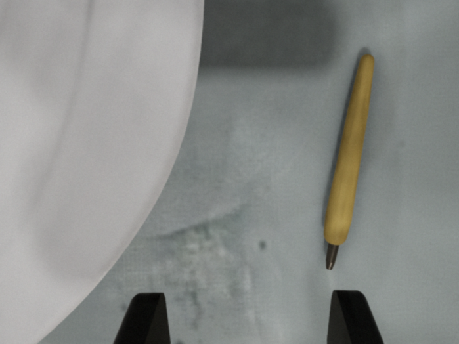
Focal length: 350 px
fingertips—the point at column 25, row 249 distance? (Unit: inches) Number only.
3.4
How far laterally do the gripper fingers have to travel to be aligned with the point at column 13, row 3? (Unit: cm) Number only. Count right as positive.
-8.4
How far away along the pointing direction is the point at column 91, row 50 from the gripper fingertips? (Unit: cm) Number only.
6.4
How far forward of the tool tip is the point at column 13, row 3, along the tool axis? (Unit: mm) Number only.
71
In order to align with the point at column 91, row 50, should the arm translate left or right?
left
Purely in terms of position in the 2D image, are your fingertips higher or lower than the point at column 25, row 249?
lower
